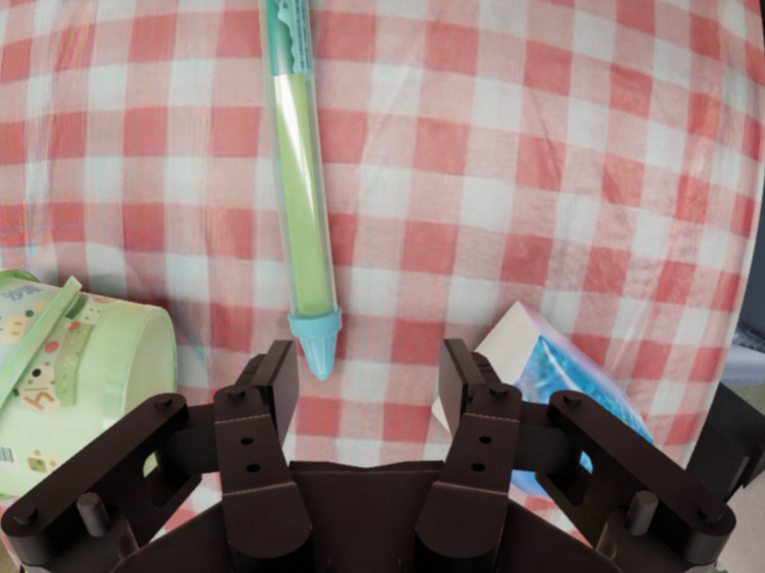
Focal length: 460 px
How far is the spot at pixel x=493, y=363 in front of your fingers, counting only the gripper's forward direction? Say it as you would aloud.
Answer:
Ten centimetres
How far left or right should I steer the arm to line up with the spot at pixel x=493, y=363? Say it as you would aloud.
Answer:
Right: seven centimetres
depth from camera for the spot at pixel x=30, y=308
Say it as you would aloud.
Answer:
Nineteen centimetres
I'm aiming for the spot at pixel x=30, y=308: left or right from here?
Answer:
Left
